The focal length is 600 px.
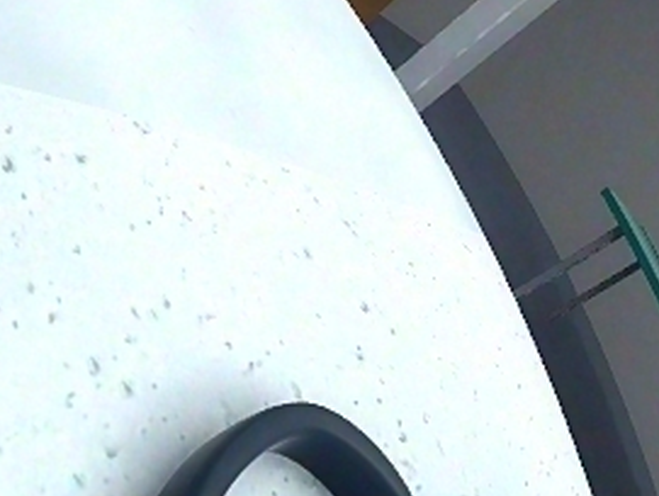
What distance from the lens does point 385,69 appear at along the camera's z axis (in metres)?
0.64

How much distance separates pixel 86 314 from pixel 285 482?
9.8 cm

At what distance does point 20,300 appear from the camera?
0.17 metres

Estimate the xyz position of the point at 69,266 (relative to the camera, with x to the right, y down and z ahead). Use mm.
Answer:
(-91, 5, 197)

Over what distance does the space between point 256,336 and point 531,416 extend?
0.27 metres

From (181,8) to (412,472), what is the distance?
1.050 feet

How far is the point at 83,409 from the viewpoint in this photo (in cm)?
17.1

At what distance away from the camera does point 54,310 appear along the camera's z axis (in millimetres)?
183

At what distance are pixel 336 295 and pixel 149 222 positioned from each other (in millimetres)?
113

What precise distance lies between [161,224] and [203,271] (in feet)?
0.09

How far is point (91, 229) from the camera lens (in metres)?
0.21

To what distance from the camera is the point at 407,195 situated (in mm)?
466

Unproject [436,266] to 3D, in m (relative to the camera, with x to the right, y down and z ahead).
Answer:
(0.078, 0.012, 0.434)

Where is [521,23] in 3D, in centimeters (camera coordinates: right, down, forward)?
(20.9, -23.7, 59.1)

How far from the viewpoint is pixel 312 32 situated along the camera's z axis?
0.54 metres

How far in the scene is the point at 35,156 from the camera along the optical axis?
0.699 ft

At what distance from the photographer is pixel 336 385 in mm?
272
